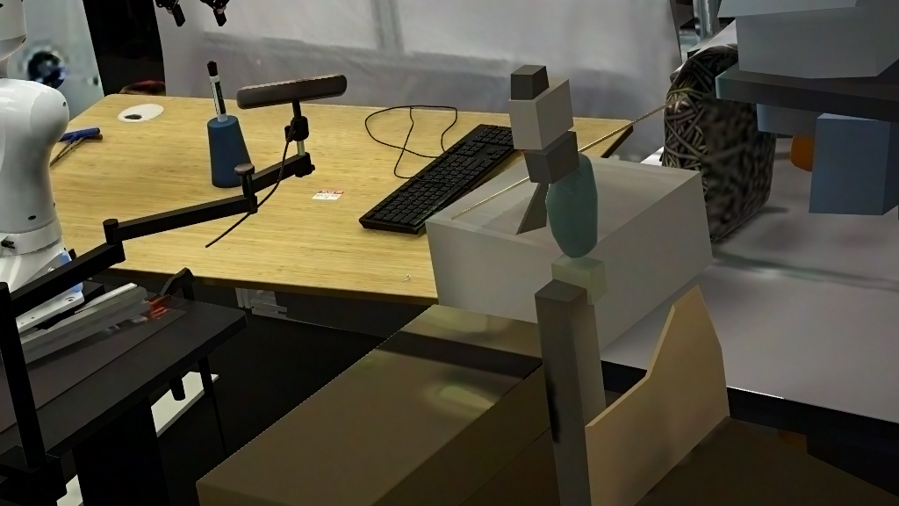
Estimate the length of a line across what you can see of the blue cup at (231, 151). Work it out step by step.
True size ~ 7.2 cm
Edge pixels: (210, 153), (247, 150)
Size in the image = sqrt((247 - 210)**2 + (153 - 150)**2) = 37 px
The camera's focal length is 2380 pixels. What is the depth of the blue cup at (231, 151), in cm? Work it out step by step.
Distance from the camera = focal length * true size / size in the image = 2380 * 7.2 / 37 = 463.1 cm
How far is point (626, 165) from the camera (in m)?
3.66
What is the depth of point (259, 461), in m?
3.20
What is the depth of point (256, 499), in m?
3.12
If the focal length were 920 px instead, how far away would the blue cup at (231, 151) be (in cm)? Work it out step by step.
Distance from the camera = focal length * true size / size in the image = 920 * 7.2 / 37 = 179.0 cm
